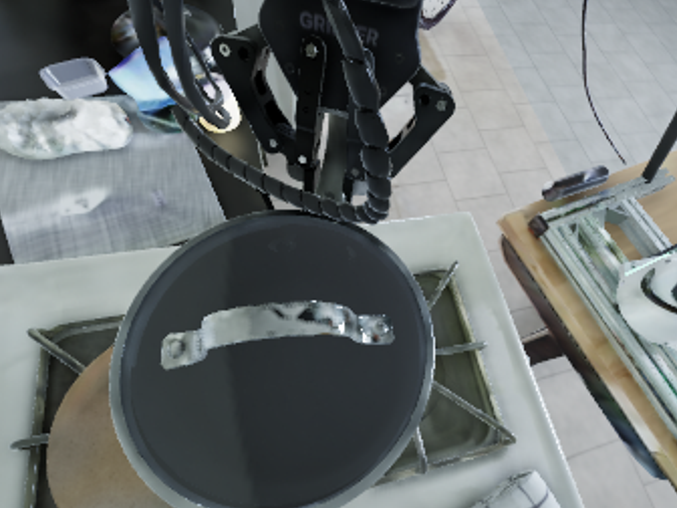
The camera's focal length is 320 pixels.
Tell me how far it is between the spot at (200, 204) and the spot at (426, 222). [inches]

About 16.2 inches

Let me know the depth of the saucepan lid at (202, 384). [inches]

About 6.3 inches

I need to know if the clear tub at (73, 87) is closer than 70 inches to the camera.

Yes

More than 10 inches between the camera and the spot at (426, 222)?

Yes

